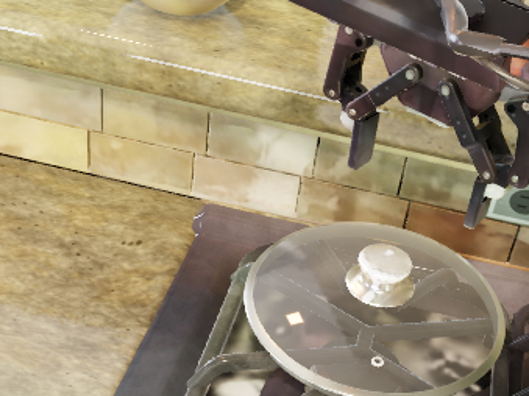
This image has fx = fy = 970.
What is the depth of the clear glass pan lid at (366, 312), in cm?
70.3
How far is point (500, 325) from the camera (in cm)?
71.5
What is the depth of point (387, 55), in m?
0.60
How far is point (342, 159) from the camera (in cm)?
85.1
